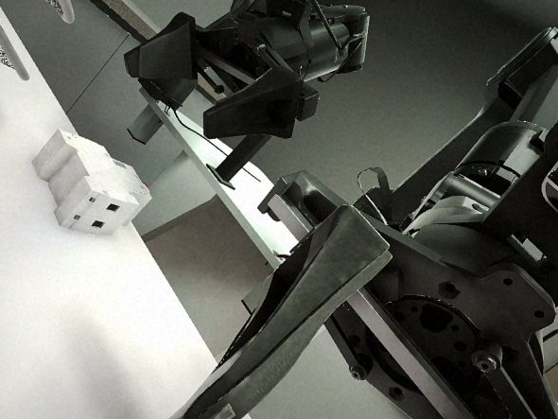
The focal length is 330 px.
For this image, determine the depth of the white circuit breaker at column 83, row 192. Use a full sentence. The distance between the lens and the white circuit breaker at column 83, row 192 is 224 millimeters.
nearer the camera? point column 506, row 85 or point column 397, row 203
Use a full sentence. From the camera's viewpoint, the closer of point column 506, row 85 and point column 397, row 203 is point column 506, row 85.
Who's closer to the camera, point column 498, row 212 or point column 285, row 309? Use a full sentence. Checking point column 498, row 212 against point column 285, row 309, the one with less depth is point column 285, row 309.
